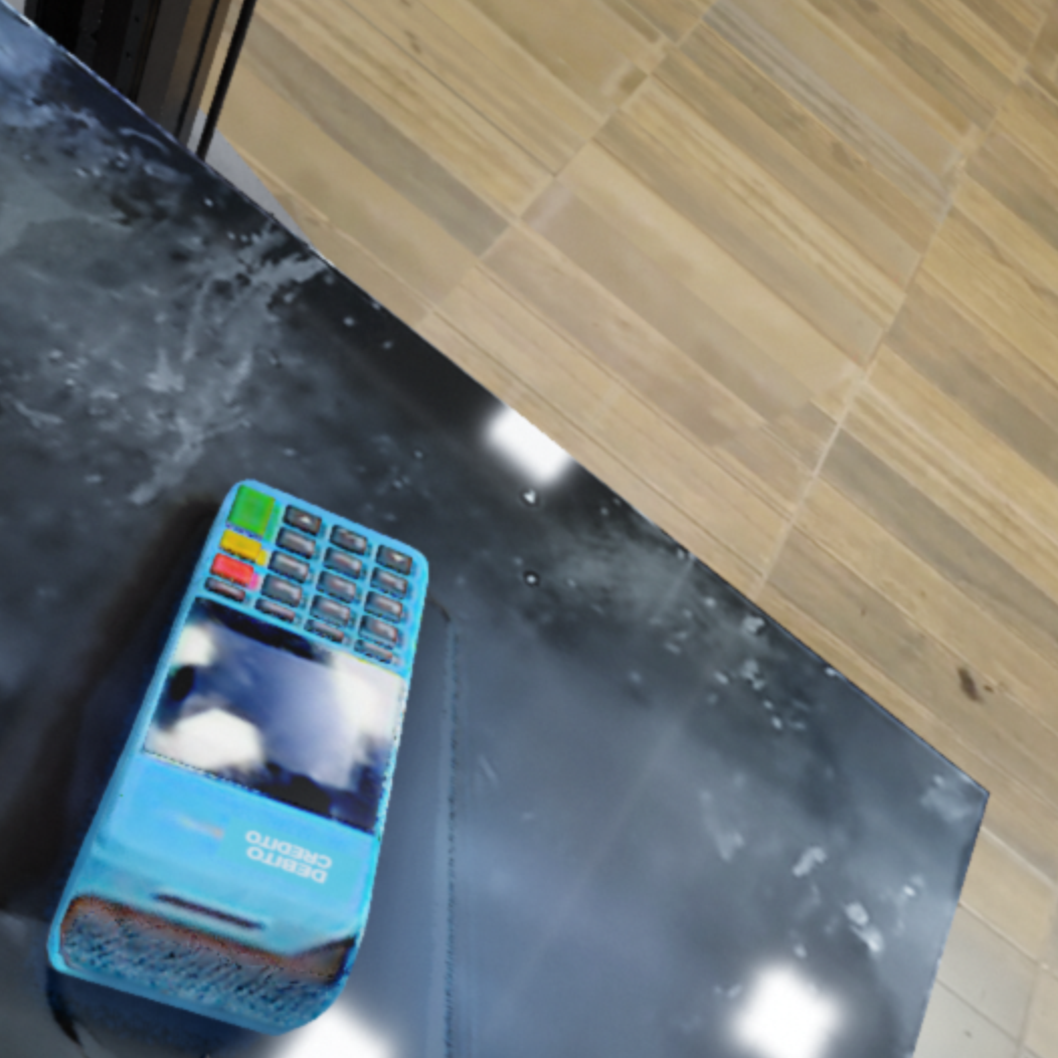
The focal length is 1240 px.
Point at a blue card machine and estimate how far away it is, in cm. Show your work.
Pixel: (240, 914)
Edge pixels: (136, 718), (386, 818)
Span in the image = sqrt((386 - 136)**2 + (818 - 718)**2) = 269 px
Physical span ~ 7.2 cm
Distance = focal length * physical span / span in the image = 1240 * 7.2 / 269 = 33.2 cm
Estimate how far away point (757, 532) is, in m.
1.839
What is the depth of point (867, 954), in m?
0.461
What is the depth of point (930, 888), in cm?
48.7
